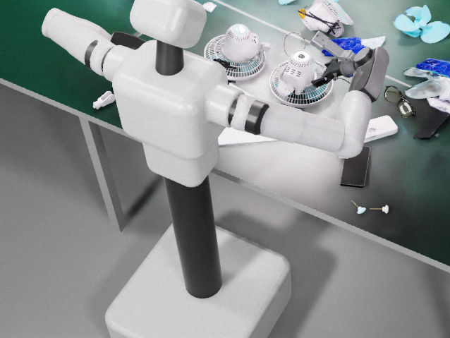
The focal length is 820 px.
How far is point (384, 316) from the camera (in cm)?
297.5
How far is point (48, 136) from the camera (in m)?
3.61
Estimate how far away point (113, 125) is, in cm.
263.5
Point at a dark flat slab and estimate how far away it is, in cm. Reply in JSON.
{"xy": [440, 117], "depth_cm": 259.8}
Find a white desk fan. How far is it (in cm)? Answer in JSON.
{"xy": [298, 73], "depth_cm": 259.9}
